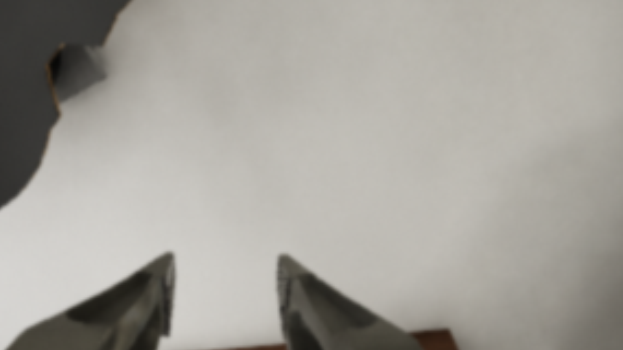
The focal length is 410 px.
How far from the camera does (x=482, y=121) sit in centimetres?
29.2

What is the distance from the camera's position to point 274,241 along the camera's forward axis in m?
0.324

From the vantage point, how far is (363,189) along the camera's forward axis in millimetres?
308

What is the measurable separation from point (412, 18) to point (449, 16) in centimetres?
2.0

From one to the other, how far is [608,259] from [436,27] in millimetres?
212

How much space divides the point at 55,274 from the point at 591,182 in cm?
41.3

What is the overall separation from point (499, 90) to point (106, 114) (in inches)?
10.18

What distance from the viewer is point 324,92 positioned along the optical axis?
0.275 m

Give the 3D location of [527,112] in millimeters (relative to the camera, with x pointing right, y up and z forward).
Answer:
(129, 39, 291)

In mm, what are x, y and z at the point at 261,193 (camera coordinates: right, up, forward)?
(-40, -14, 305)

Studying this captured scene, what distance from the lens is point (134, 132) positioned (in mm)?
277

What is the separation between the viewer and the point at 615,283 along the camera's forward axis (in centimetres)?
35.3

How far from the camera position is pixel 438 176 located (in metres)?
0.307

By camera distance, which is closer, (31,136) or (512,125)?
(31,136)

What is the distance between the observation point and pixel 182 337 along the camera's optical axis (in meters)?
0.366

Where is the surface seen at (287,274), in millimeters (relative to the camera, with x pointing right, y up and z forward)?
(-9, -31, 132)

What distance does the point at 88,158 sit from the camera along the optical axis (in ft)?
0.930

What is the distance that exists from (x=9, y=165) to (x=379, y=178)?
23.1 centimetres

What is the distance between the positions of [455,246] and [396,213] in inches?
2.03

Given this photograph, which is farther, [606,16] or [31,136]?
[606,16]
